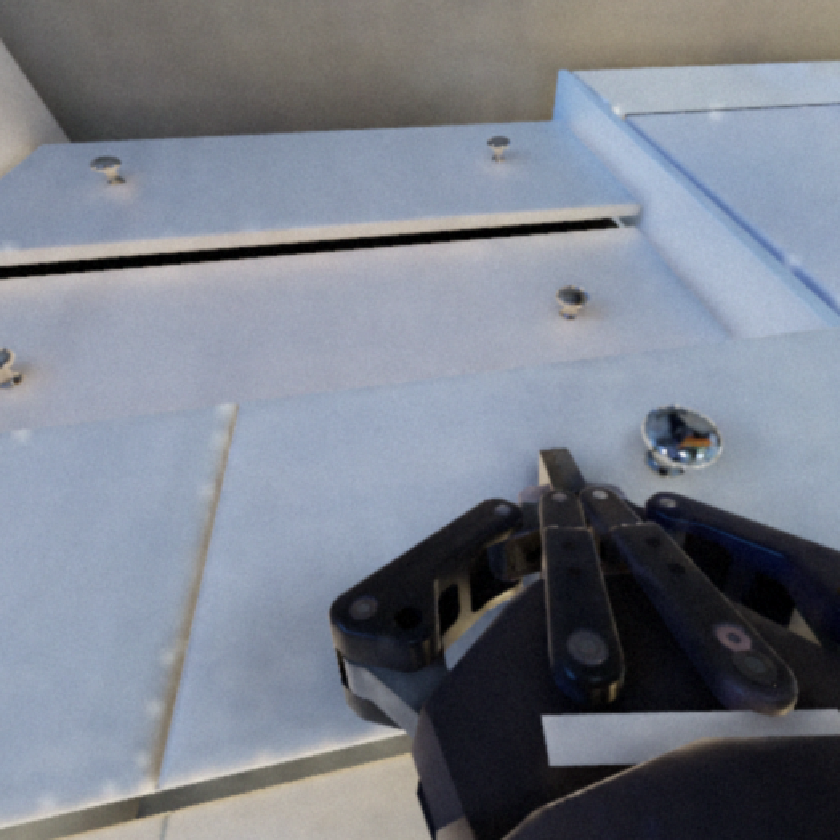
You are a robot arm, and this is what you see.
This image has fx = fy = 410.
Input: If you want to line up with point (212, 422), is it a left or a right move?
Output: left
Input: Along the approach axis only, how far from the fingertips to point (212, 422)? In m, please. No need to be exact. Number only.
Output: 0.03
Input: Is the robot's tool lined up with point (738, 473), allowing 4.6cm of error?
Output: No
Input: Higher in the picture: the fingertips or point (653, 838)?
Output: The fingertips
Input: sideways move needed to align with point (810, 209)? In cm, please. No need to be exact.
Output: 29 right
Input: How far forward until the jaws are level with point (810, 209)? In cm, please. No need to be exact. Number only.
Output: 29
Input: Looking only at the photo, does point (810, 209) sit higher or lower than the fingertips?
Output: Higher
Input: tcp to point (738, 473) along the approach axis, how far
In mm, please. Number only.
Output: 7
